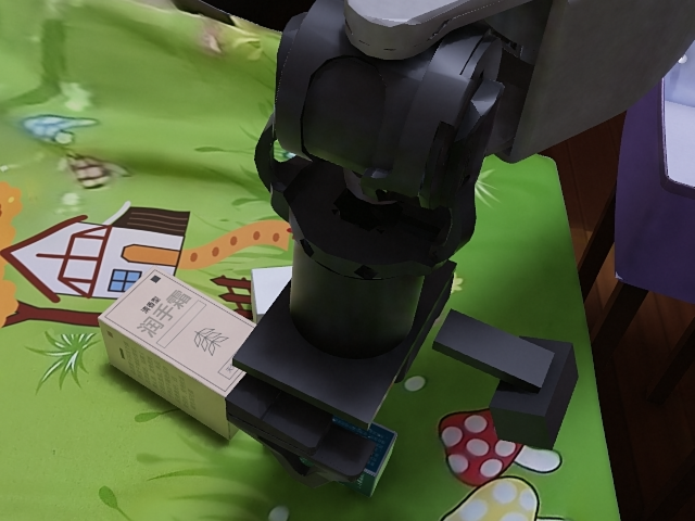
Q1. camera distance: the spot at <666, 36> less than the spot at <692, 368>? Yes or no?
A1. Yes

Q2. how far away is the spot at <470, 101> from the camera in this shot
A2. Roughly 26.2 centimetres

Q3. Which one is deeper in the image, the spot at <620, 194> or the spot at <539, 422>?
A3. The spot at <620, 194>

Q4. Find the distance between the spot at <400, 287> and the camera.
A4. Roughly 32.6 centimetres

